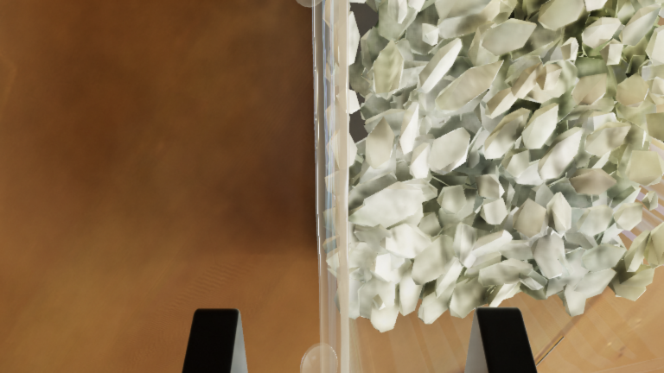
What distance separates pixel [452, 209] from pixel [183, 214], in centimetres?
8.4 centimetres

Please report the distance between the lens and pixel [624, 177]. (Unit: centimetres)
23.6 centimetres

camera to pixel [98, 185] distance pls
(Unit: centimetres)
22.1 centimetres

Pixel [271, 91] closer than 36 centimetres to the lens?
Yes

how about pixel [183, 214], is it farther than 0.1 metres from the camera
Yes

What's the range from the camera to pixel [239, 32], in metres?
0.210 metres

